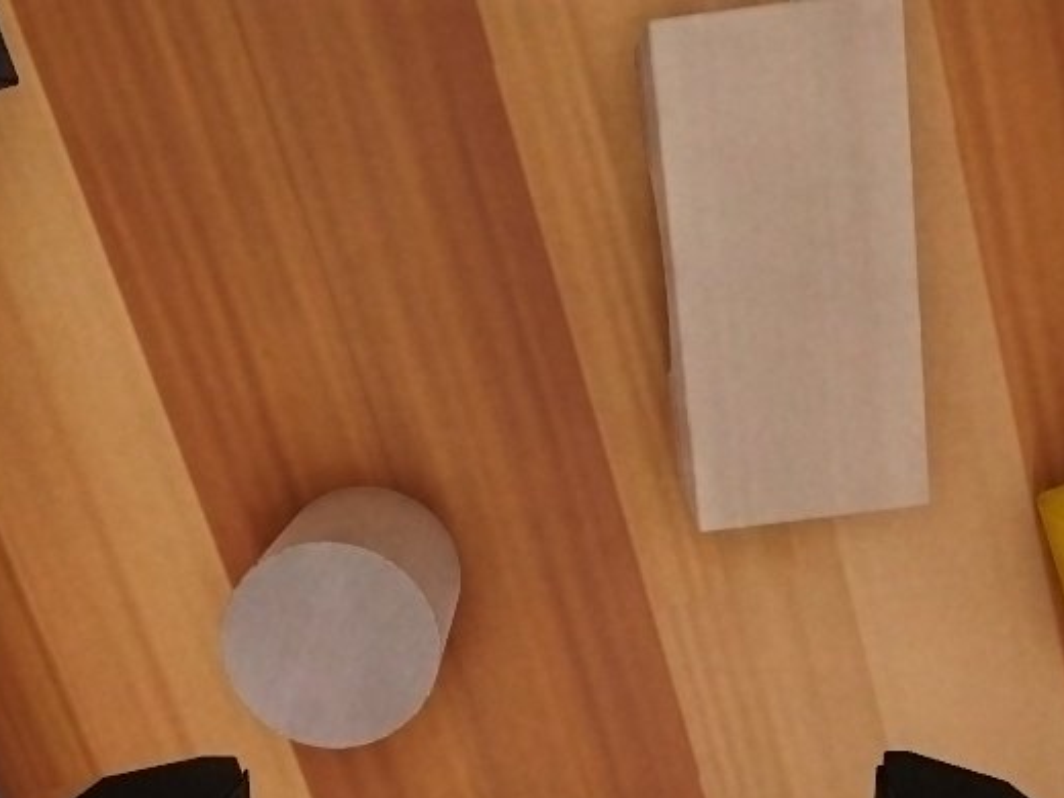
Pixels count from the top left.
Query: Ignore everything else; how wide is the wooden cylinder?
Result: 3.8 cm
Query: Could you work out the distance between the wooden cylinder at <363, 661> and the wooden arch block at <809, 164>?
Result: 8.2 cm
